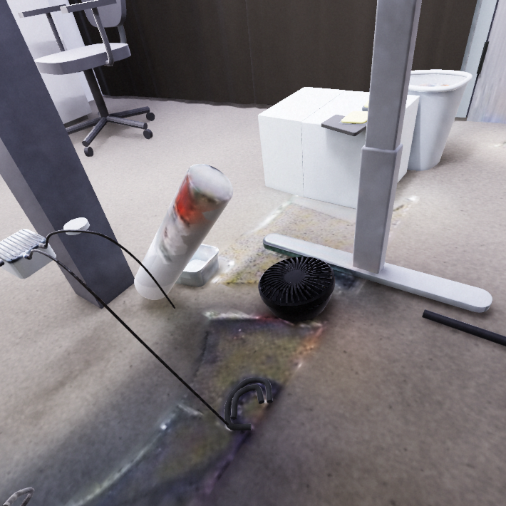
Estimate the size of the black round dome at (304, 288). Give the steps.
Real size ~ 19.8 cm
Opposite edges: (258, 288), (334, 288)
Size in the image = 334 - 258 = 76 px
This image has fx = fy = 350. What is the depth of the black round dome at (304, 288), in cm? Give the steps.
Distance from the camera = focal length * real size / size in the image = 350 * 19.8 / 76 = 91.2 cm
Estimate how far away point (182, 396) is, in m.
0.82
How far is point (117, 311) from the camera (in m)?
1.07
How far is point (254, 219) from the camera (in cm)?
135.3
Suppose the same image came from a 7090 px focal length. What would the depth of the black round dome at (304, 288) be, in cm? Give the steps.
Distance from the camera = focal length * real size / size in the image = 7090 * 19.8 / 76 = 1847.1 cm
